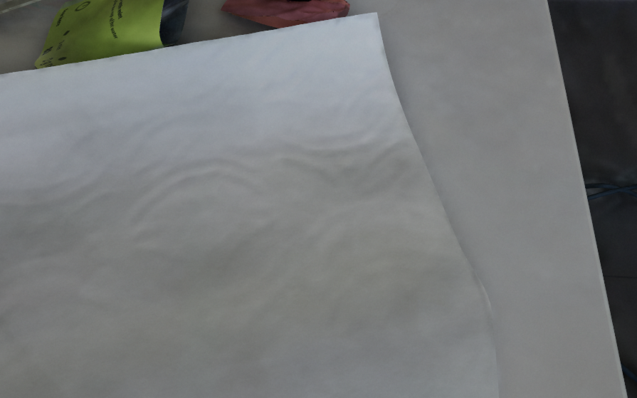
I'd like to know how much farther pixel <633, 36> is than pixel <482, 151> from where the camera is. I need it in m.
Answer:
1.416 metres
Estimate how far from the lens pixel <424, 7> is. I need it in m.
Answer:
0.357 metres
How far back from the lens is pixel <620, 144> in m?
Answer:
1.515 metres
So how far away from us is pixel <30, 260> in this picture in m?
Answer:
0.266 metres
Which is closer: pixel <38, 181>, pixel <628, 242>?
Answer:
Pixel <38, 181>
